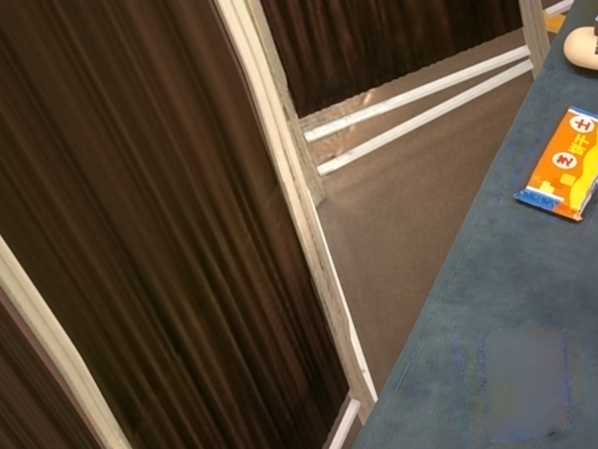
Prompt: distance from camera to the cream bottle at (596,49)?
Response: Approx. 3.16 metres

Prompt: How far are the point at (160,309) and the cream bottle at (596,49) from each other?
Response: Approx. 0.80 metres

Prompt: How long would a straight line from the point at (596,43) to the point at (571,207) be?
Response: Approx. 0.26 metres

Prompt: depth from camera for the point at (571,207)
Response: Approx. 3.07 metres

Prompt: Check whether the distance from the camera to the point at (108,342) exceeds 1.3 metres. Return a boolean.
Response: True

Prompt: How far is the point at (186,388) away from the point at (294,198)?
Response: Approx. 0.31 metres

